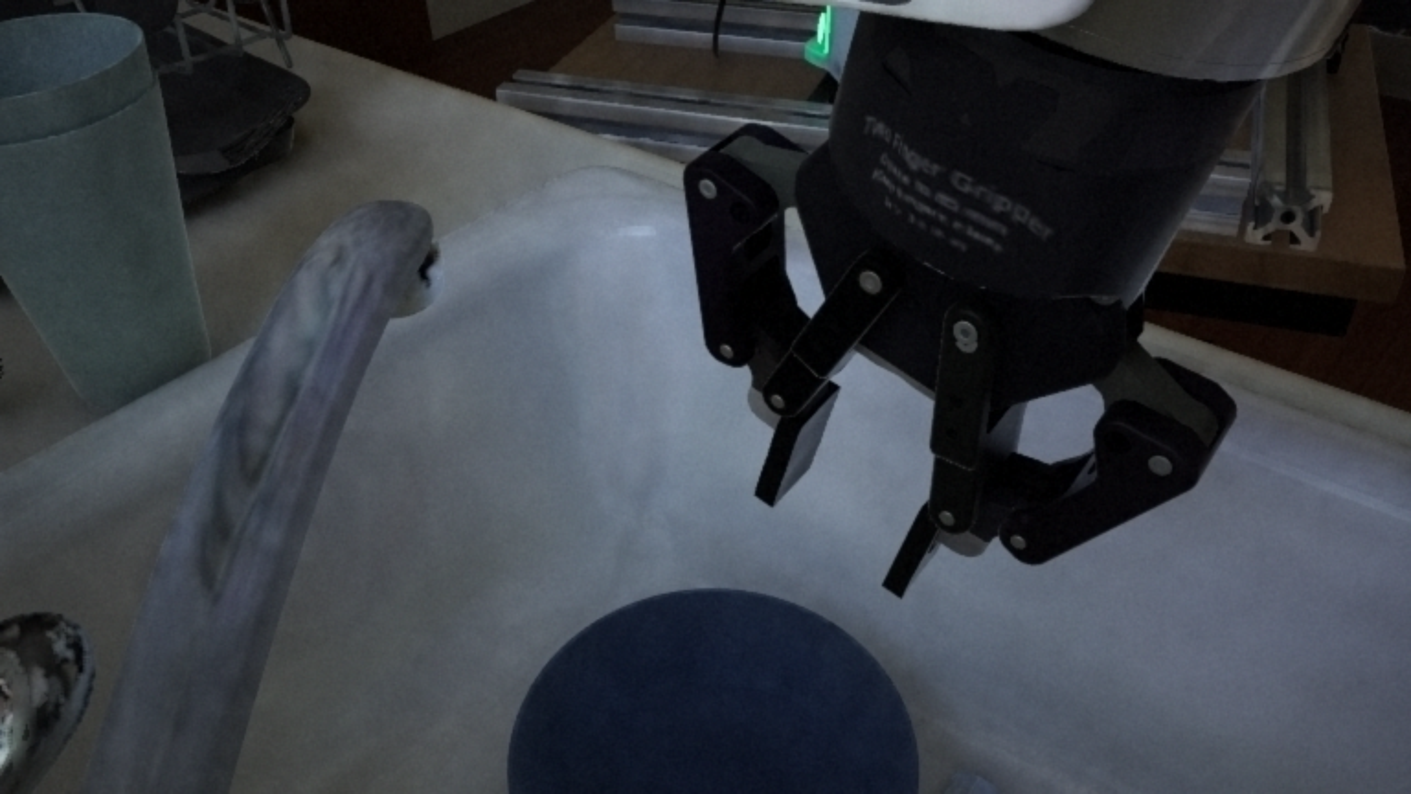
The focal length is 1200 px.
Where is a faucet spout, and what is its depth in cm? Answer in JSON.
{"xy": [199, 583], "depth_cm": 23.6}
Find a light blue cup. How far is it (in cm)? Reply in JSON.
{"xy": [67, 50], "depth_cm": 48.2}
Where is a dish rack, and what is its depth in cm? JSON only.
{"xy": [160, 21], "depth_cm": 60.4}
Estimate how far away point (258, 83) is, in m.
0.723
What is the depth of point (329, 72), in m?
0.798
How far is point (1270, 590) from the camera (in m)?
0.455
